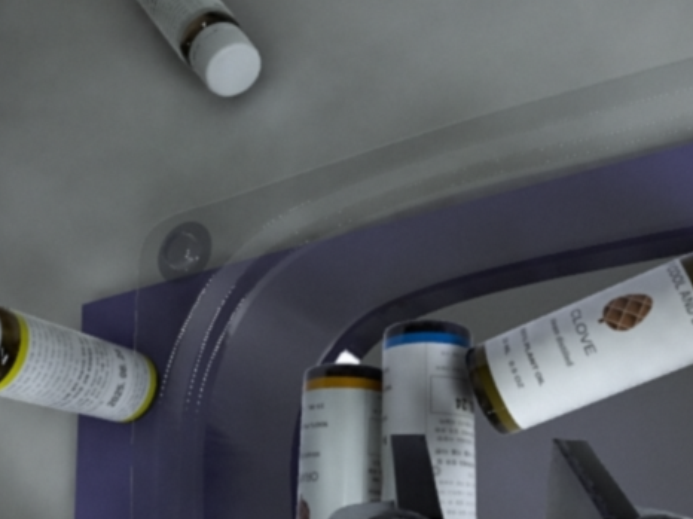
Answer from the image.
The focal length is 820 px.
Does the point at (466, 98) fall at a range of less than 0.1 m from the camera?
No
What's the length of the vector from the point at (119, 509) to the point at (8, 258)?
About 0.122 m
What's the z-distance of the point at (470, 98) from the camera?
About 0.257 m
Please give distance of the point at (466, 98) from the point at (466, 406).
About 0.102 m
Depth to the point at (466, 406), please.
About 0.203 m
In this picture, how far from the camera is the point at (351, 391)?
About 0.211 m
